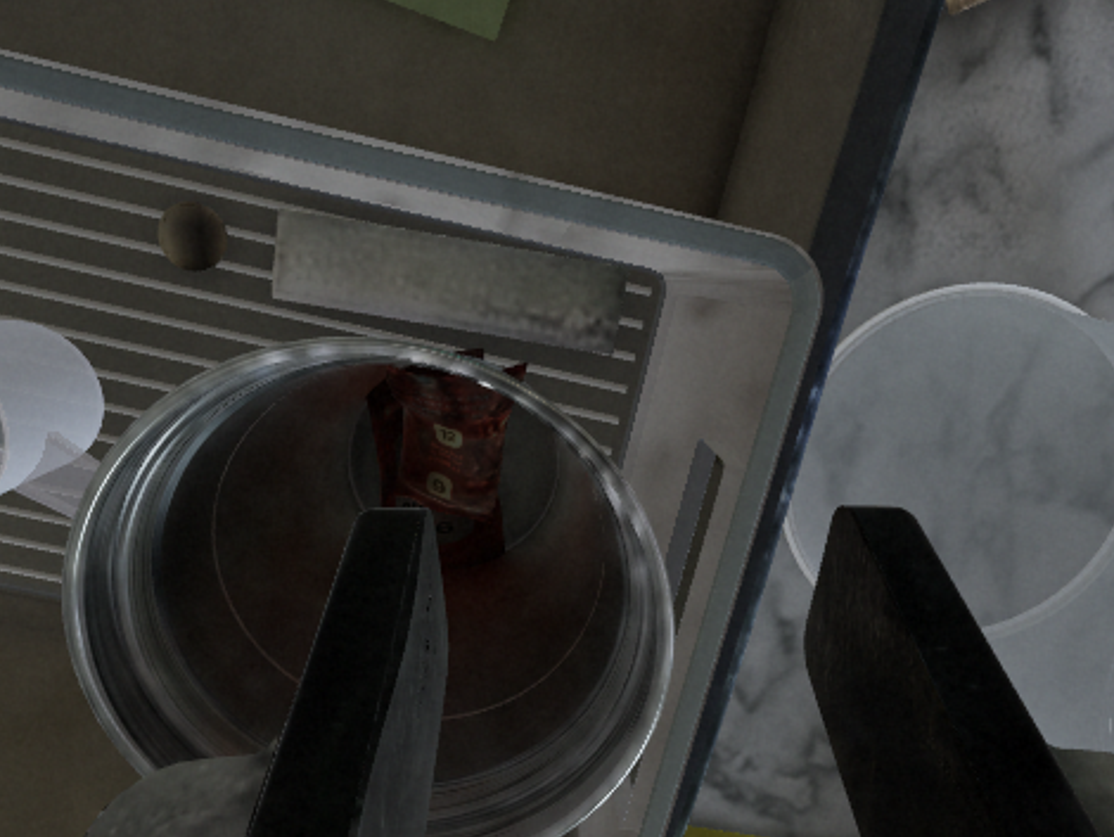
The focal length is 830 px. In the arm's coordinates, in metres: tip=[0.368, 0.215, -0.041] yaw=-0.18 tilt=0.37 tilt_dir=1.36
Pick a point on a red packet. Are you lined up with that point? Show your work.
Red packet: at (439, 451)
Spot straight below the gripper: (600, 468)
Gap right in the image ≈ -0.036 m
Gap up in the image ≈ -0.018 m (measured in the arm's xy plane; from this camera angle, the point appears above the landing spot)
Image right, in the arm's axes = (cos(yaw), sin(yaw)) = (cos(-0.18), sin(-0.18)) = (0.984, -0.179)
Image up, in the arm's axes = (-sin(yaw), cos(yaw)) = (0.179, 0.984)
Move = gap right × image right + gap up × image up = -0.036 × (0.984, -0.179) + (-0.018) × (0.179, 0.984) = (-0.039, -0.011) m
New position = tip + move = (0.368, 0.215) + (-0.039, -0.011) = (0.329, 0.204) m
Distance to move = √((-0.039)² + (-0.011)²) = 0.041 m
Lined up (within 0.02 m)? 0.041 ≥ 0.02, so no
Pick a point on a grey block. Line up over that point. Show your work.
Grey block: at (314, 271)
Spot straight below the gripper: (600, 468)
Gap right in the image ≈ -0.070 m
Gap up in the image ≈ 0.028 m
Image right, in the arm's axes = (cos(yaw), sin(yaw)) = (cos(-0.18), sin(-0.18)) = (0.984, -0.179)
Image up, in the arm's axes = (-sin(yaw), cos(yaw)) = (0.179, 0.984)
Move = gap right × image right + gap up × image up = -0.070 × (0.984, -0.179) + 0.028 × (0.179, 0.984) = (-0.064, 0.040) m
New position = tip + move = (0.368, 0.215) + (-0.064, 0.040) = (0.304, 0.255) m
Distance to move = √((-0.064)² + 0.040²) = 0.075 m
Already lined up (within 0.02 m)? 0.075 ≥ 0.02, so no
